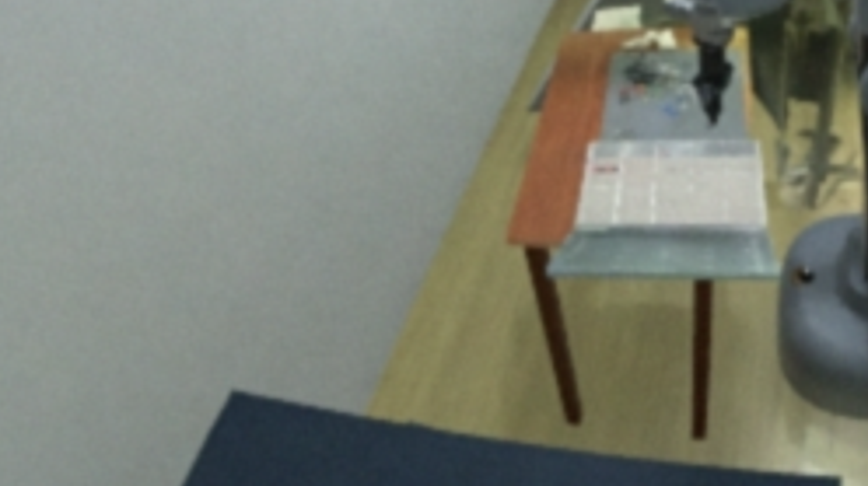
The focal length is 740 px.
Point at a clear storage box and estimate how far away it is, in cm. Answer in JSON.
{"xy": [708, 229], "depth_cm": 120.3}
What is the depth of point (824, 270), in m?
1.722
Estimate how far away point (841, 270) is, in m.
1.682
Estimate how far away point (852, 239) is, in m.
1.677
